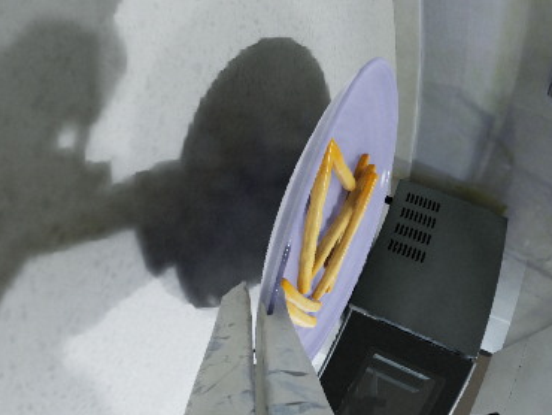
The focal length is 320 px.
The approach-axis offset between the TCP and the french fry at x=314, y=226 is 0.037m.
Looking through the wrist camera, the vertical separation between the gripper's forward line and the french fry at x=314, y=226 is 0.013m up.
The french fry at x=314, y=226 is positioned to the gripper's right.
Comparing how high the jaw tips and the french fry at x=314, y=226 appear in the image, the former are lower.
